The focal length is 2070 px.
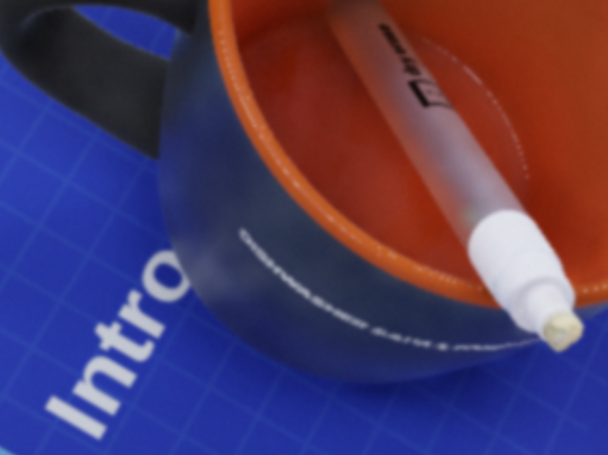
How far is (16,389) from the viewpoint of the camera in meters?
0.358

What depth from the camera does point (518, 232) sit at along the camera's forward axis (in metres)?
0.283

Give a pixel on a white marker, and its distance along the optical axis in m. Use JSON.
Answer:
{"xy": [516, 245], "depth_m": 0.280}

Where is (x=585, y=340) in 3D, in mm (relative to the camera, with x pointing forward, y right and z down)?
(388, 53, 21)

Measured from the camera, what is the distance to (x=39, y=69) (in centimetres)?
33.4

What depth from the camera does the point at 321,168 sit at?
0.374 m

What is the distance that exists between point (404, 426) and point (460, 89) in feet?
0.210

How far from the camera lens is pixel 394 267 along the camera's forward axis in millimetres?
289

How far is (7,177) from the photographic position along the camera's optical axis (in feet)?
1.214

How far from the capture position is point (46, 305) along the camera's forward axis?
364mm

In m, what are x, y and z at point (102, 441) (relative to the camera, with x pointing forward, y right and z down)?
(0.359, -0.035, 0.037)

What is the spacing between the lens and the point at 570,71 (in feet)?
1.205

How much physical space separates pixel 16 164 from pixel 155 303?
35 mm
